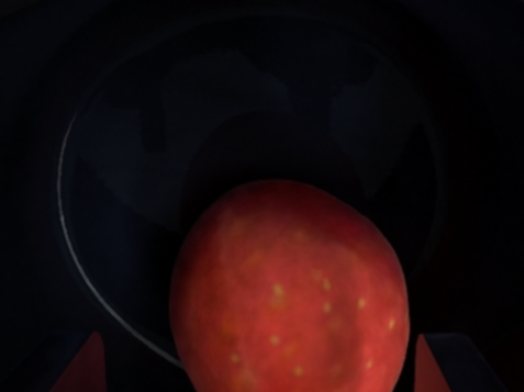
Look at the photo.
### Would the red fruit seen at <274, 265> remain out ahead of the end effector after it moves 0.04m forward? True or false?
false

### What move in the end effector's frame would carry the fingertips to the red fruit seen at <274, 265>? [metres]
Move the gripper 0.003m right, 0.013m up and 0.019m forward.

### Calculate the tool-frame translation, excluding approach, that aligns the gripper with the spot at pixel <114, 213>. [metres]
The sideways and vertical offset from the gripper's axis to the spot at pixel <114, 213> is 0.034m left and 0.014m up.

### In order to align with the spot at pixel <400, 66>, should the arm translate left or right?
The spot at pixel <400, 66>? right.

